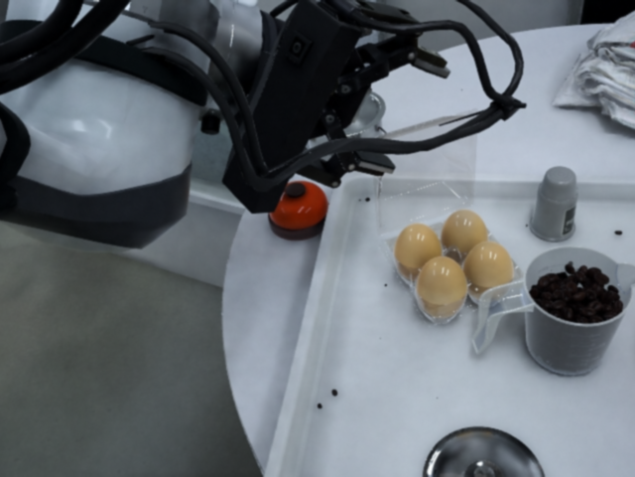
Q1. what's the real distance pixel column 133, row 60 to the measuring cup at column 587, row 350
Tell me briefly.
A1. Roughly 40.1cm in a straight line.

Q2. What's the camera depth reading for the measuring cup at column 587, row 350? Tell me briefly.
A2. Around 50.3cm.

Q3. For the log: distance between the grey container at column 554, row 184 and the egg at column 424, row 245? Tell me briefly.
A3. Around 14.4cm.

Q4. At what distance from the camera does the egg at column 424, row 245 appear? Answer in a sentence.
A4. The egg at column 424, row 245 sits about 58.6cm away.

